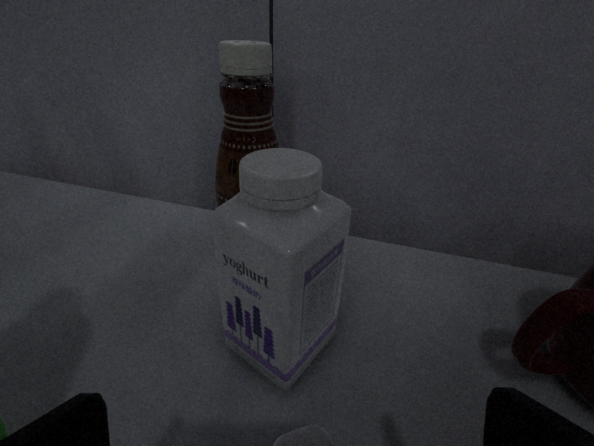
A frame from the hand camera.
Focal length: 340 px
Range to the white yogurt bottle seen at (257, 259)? 152 millimeters.
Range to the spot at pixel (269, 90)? 222 millimeters.
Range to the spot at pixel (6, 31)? 334 millimeters.
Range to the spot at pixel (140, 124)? 338 millimeters.
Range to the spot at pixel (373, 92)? 264 millimeters.
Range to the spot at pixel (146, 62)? 305 millimeters.
